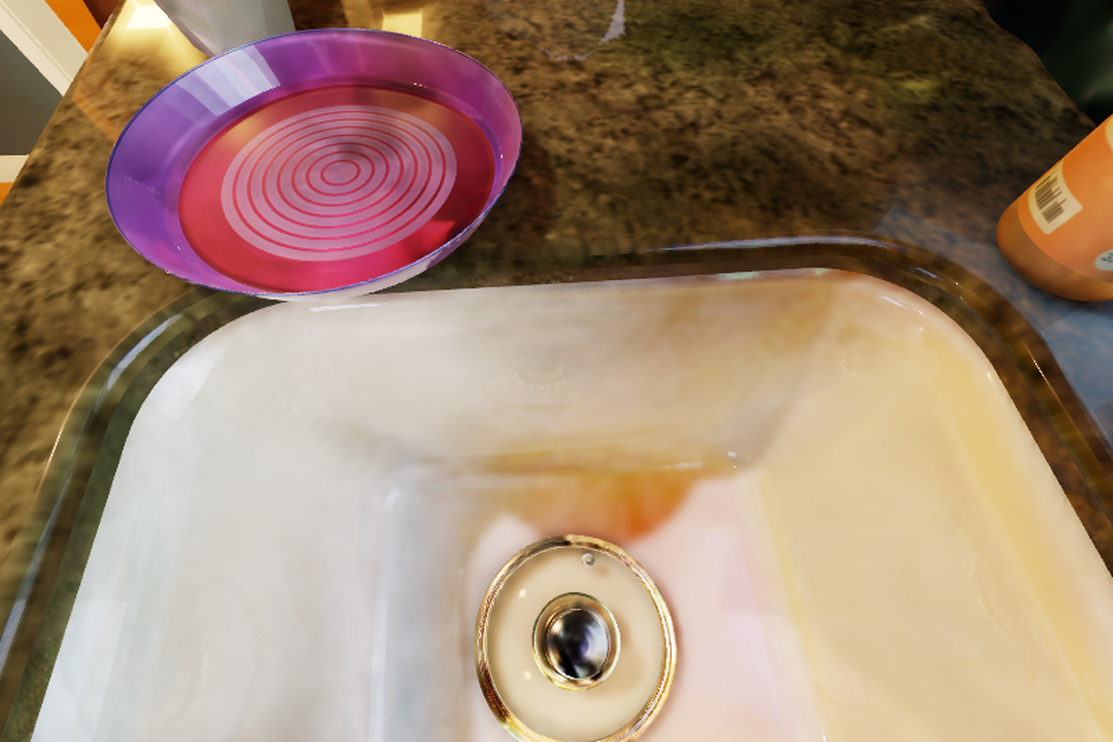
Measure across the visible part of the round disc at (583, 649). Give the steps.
Physical size ≈ 15.5 cm
Opposite edges: (473, 649), (676, 649)
Apparent size = 676 - 473 = 203 px
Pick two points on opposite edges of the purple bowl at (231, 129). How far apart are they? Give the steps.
Physical size ≈ 18.7 cm
Opposite edges: (107, 164), (517, 164)
Apparent size = 517 - 107 = 410 px
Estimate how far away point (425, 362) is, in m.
0.254
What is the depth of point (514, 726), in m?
0.307
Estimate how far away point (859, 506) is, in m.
0.278
